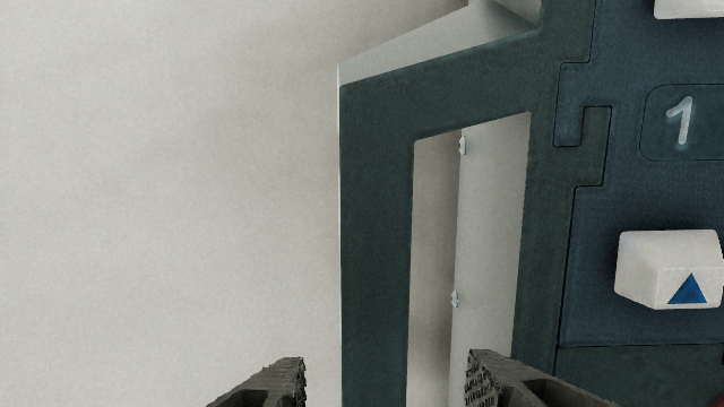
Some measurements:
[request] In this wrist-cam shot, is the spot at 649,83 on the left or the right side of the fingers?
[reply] right
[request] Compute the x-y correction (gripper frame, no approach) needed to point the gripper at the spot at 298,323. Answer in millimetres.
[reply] 22 millimetres left, 46 millimetres down
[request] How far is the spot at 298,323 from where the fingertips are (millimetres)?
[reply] about 114 millimetres
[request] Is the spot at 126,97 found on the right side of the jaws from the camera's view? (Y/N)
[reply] N
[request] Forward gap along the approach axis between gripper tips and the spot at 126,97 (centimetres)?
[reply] about 10.2 centimetres
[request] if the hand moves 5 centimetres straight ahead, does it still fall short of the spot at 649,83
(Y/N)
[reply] N
